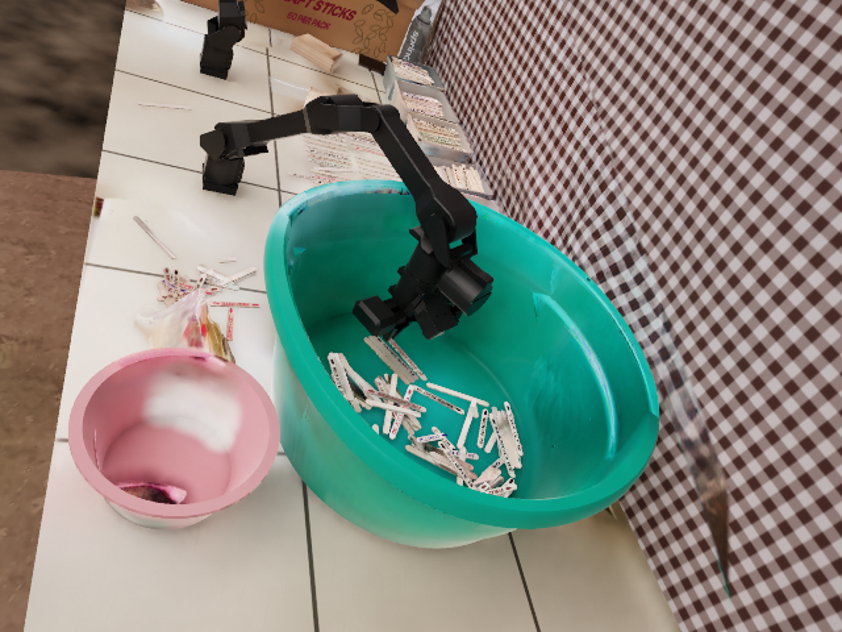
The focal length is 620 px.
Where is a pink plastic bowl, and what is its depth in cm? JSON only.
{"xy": [204, 414], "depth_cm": 81.7}
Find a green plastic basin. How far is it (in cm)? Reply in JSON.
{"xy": [594, 449], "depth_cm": 89.6}
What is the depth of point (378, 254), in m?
1.014
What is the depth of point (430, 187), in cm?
87.0
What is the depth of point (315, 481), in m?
0.805
